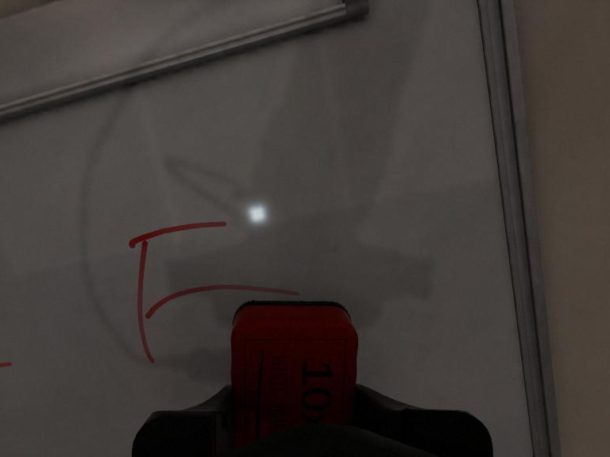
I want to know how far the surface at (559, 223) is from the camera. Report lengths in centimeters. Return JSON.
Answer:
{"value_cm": 24.4}
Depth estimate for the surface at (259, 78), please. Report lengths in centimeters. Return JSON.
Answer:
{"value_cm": 19.2}
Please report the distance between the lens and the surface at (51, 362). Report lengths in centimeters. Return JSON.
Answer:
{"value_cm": 21.2}
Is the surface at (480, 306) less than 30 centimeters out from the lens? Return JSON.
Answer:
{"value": true}
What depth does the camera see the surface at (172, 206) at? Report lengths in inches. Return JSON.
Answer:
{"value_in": 7.9}
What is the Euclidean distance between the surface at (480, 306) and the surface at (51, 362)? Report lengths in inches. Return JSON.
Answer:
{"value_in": 11.8}
